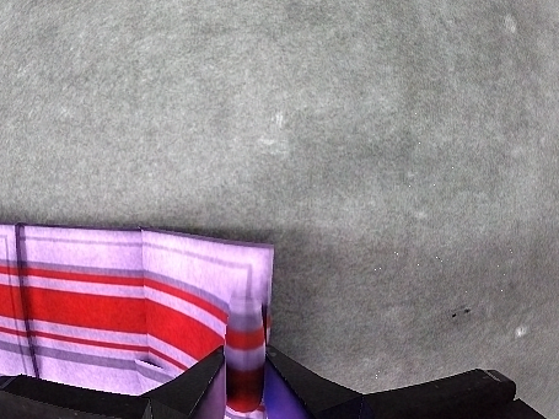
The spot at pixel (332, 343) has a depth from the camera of 0.178 m.
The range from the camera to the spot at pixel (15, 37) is 0.133 m.
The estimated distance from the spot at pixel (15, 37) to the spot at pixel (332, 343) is 0.260 m.
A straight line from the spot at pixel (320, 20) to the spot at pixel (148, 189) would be 0.131 m long.
